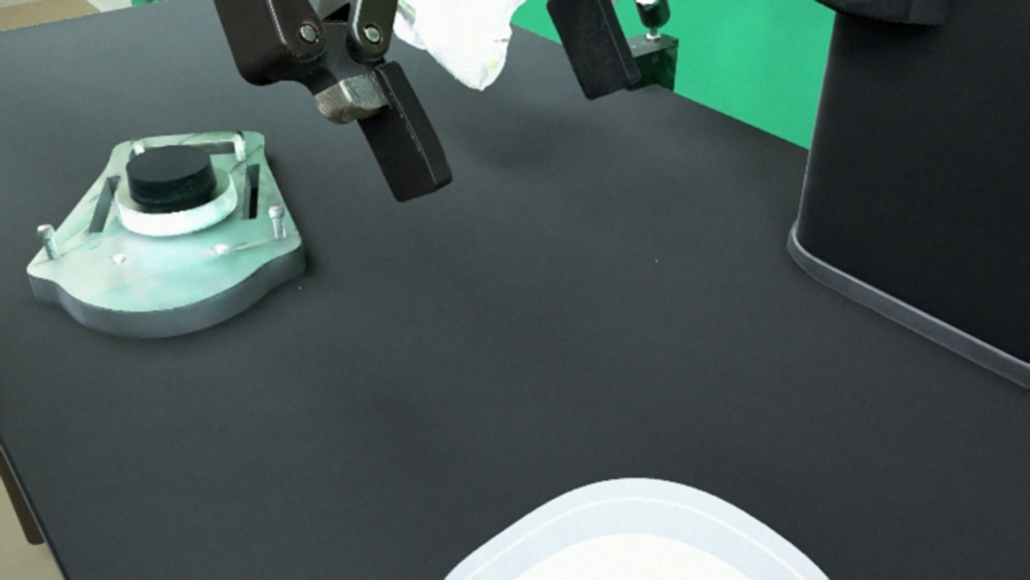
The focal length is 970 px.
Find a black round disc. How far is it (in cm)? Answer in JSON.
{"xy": [169, 196], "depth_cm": 71.1}
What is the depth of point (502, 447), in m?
0.561
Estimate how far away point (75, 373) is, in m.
0.617
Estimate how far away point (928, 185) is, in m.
0.614
